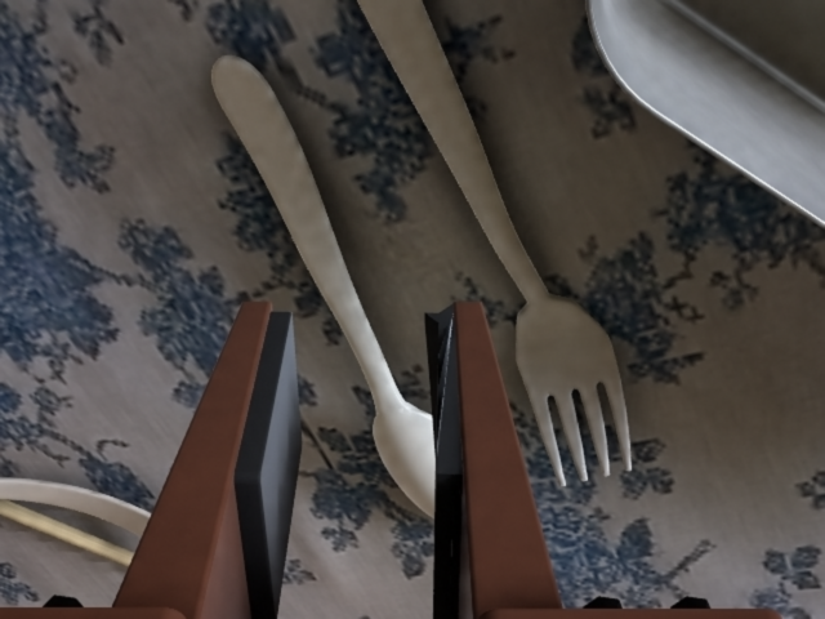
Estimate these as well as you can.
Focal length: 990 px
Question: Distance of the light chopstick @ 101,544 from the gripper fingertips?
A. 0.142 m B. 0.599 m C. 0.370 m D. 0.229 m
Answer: D.

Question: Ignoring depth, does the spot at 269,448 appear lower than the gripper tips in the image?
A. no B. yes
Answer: B.

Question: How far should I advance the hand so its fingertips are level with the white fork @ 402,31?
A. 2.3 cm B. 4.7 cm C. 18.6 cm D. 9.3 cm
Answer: D.

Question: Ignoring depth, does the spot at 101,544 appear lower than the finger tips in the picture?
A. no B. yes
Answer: B.

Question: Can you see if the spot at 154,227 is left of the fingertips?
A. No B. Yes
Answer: B.

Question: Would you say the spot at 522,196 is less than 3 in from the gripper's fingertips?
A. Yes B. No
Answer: B.

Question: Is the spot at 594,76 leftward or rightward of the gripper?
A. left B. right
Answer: B.

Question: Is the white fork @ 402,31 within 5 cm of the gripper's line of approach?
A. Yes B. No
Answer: A.

